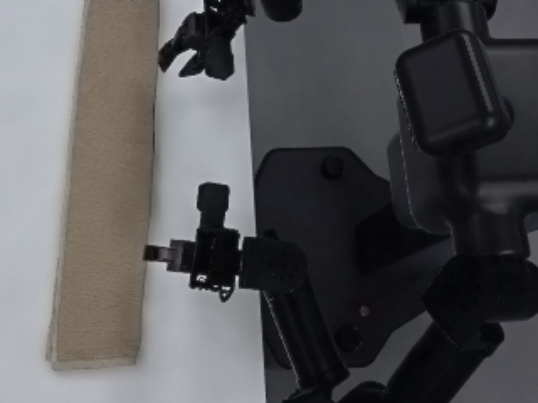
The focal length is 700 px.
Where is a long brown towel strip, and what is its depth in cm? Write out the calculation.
Position in the image: (128, 79)
Edges: (65, 177), (152, 184)
Apparent span = sqrt((152 - 65)^2 + (184 - 177)^2) = 87 px
Actual span: about 17.1 cm
Depth = focal length * actual span / apparent span = 700 * 17.1 / 87 = 137.6 cm
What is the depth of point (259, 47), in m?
2.47
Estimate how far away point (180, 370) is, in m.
1.31
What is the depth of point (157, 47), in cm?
152.1
